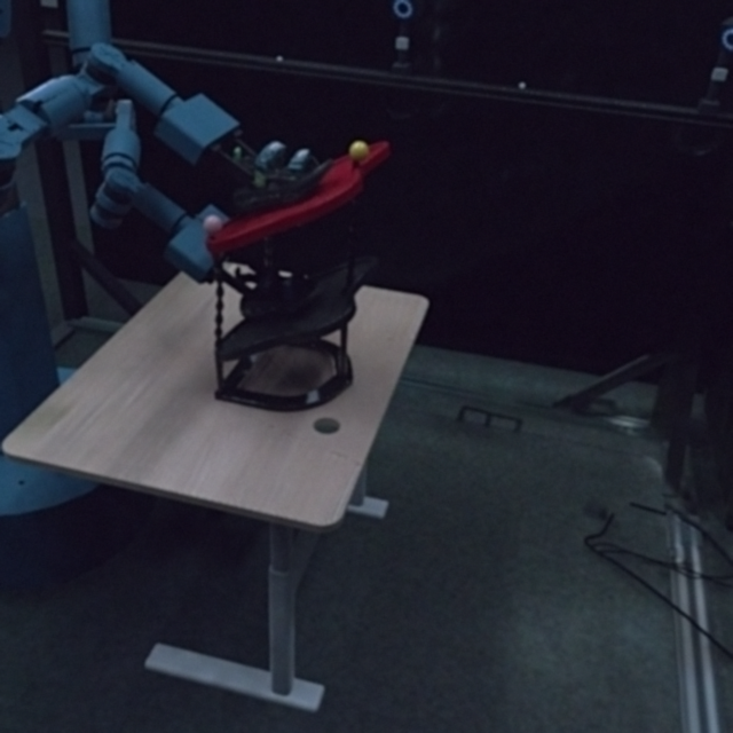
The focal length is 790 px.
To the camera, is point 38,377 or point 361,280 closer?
point 361,280

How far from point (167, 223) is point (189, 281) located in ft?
1.46

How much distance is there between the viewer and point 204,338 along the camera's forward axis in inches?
65.34

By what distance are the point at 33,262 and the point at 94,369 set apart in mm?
306

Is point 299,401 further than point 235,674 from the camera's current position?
No

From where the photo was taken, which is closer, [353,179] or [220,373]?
[353,179]

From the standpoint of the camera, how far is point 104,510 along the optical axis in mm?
1782

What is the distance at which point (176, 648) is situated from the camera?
1703 millimetres

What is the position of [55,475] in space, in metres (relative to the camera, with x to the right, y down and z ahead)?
(-0.687, 0.242, 1.756)

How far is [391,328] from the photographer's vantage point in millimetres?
1741

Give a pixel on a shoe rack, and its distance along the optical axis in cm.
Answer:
[230,237], 127.9 cm

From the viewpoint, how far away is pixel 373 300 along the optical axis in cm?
184.3

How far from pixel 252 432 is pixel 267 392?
0.413ft

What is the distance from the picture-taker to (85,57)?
1612 mm

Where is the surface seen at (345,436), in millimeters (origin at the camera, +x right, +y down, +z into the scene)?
(-38, 125, 1408)

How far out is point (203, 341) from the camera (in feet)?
5.41

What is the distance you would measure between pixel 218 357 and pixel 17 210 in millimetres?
545

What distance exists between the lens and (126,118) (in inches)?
63.95

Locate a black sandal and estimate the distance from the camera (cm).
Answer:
(284, 188), 130.2 cm
